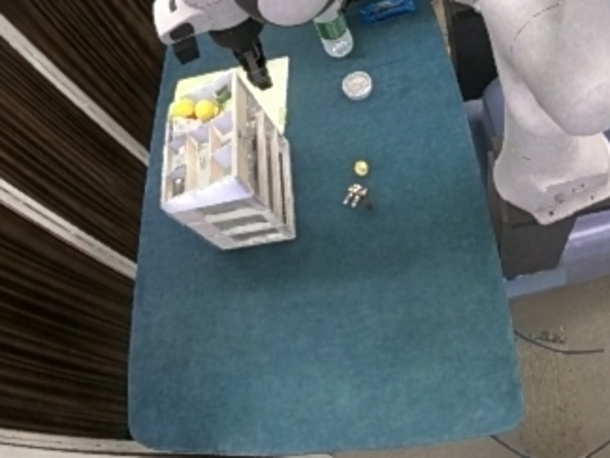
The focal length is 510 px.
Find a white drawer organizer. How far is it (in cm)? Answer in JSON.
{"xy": [245, 215], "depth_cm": 82.1}
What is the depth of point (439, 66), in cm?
100.1
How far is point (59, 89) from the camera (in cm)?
137.9
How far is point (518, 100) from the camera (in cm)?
61.7
